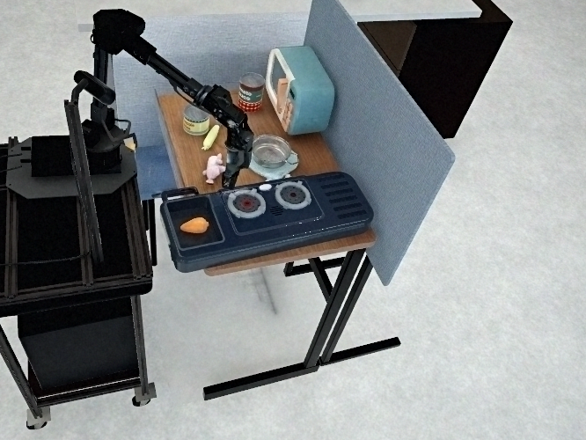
Of the tomato sauce can at (x=250, y=84) and the dark blue toy stove at (x=282, y=218), which lies nearer to the camera? That's the dark blue toy stove.
what is distance between the tomato sauce can at (x=250, y=84) and the spot at pixel (x=198, y=126)
A rough figure will do. Somewhere around 0.2 meters.
What is the true 3D distance from the silver pot at (x=274, y=150) to the dark blue toy stove at (x=282, y=218)? A rough figure will do. Somewhere around 0.3 meters.
Quick one: depth of the spot at pixel (x=198, y=126)? A rough figure will do. That's 1.3 meters.
Tell me if the silver pot at (x=274, y=150) is nearer to the camera than 3 meters. yes
Of the two, the spot at pixel (x=78, y=353) and the spot at pixel (x=410, y=216), which is closest to the camera? The spot at pixel (x=410, y=216), by the look of it.
